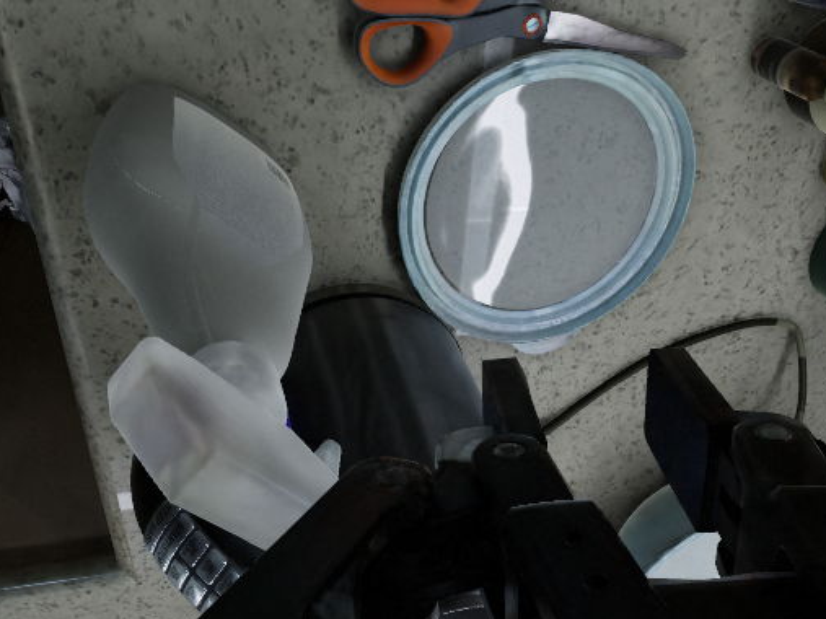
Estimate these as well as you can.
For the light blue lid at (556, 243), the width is 0.189 m.
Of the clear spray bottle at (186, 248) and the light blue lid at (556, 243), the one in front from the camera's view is the clear spray bottle.
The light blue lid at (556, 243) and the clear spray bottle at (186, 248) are 0.287 m apart.
